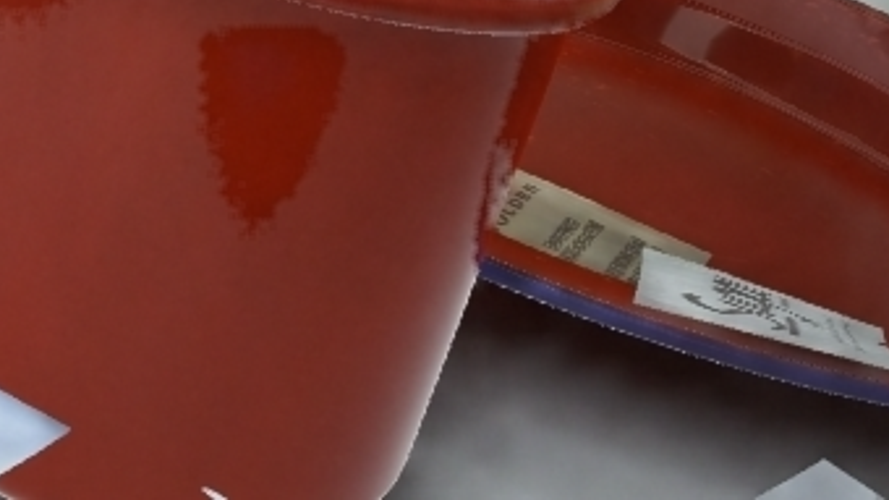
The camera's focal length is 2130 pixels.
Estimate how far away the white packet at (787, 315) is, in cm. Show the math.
Physical size ≈ 4.4 cm
Endpoints: (640, 275), (886, 342)
Apparent size = √((886 - 640)² + (342 - 275)²) = 255 px
Depth = focal length × physical size / apparent size = 2130 × 4.4 / 255 = 36.8 cm
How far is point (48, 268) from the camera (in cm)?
25.4
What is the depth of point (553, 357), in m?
0.350
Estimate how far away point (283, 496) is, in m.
0.264
